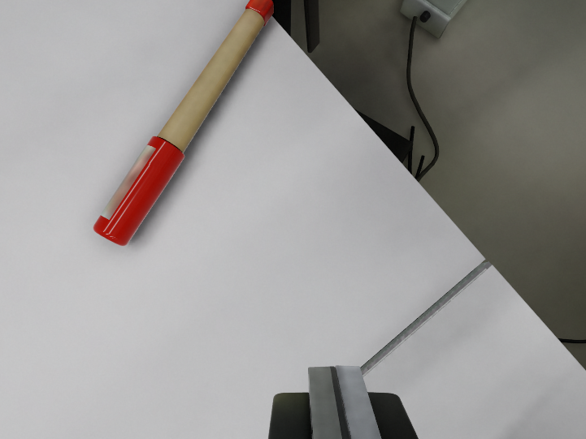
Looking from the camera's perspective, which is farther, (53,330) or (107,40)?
(107,40)

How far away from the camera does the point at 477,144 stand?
988 mm

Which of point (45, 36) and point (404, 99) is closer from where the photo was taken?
point (45, 36)

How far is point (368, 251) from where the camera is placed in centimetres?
20.5

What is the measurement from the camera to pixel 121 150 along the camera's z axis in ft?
0.695

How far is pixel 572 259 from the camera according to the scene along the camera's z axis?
94.6 centimetres

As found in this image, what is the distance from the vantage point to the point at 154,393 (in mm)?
193

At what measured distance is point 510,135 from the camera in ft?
3.256

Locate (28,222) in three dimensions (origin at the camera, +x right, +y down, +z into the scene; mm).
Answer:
(-115, 1, 205)

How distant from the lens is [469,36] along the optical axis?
40.71 inches

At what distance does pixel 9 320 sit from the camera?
0.198 meters

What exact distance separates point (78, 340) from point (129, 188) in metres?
0.067

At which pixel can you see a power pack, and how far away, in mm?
[423, 1], 966 mm

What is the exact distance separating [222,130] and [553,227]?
93.8 centimetres

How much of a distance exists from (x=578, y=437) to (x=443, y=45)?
990 mm

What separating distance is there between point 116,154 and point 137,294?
0.064 metres

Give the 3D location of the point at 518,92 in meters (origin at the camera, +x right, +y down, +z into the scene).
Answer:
(0.496, -0.281, 1.011)

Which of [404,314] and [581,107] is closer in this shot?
[404,314]
